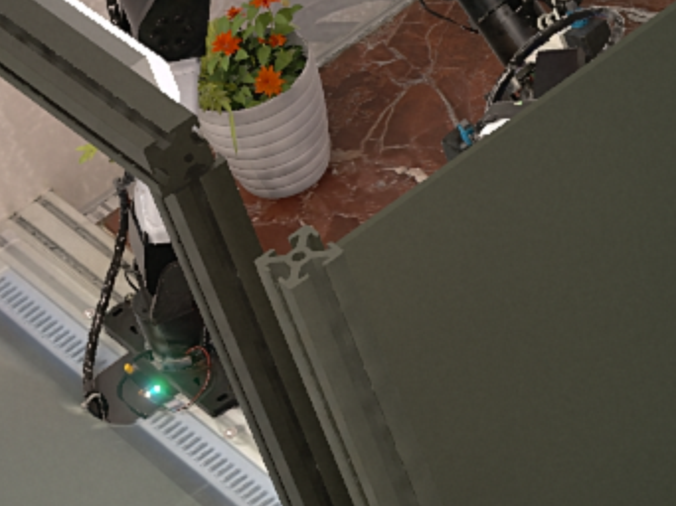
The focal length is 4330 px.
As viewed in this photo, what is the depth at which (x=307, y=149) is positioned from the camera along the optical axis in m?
4.045

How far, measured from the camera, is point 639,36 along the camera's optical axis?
2.618 m

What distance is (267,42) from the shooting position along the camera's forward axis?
399.3 cm

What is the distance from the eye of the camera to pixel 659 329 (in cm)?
273.1

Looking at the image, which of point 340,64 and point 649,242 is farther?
point 340,64

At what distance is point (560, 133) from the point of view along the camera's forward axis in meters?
2.613

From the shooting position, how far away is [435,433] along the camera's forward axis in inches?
104.58

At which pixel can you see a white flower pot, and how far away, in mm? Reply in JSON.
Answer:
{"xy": [250, 76], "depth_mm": 4004}

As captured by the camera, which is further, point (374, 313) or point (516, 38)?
point (516, 38)

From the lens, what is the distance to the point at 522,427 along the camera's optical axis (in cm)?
269.7

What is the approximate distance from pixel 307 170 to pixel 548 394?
1384mm

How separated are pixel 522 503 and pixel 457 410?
3.91 inches

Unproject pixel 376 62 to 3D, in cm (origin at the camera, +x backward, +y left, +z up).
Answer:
(-420.3, -3.7, 18.5)

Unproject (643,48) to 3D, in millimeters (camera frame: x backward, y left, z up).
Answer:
(-2624, -185, 124)

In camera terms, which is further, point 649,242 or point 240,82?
point 240,82

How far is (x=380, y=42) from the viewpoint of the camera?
4.225 metres

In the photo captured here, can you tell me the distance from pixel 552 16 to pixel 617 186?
1081mm

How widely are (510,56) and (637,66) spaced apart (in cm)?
115.3
